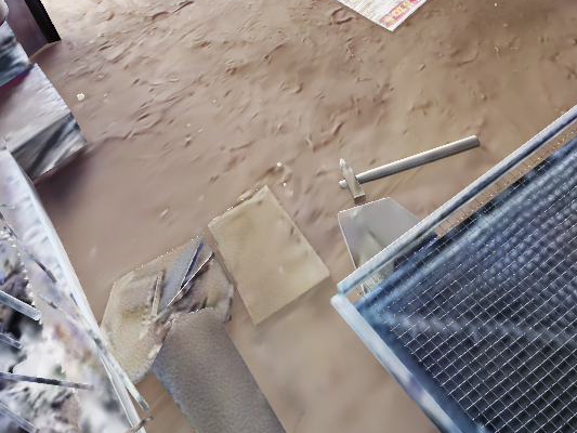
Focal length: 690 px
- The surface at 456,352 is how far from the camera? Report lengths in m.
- 1.91 meters
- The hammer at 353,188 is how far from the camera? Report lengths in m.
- 2.31 meters
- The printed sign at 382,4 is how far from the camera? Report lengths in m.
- 2.76 meters
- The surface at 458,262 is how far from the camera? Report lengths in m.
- 2.05 meters
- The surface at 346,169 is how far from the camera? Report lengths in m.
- 2.35 meters
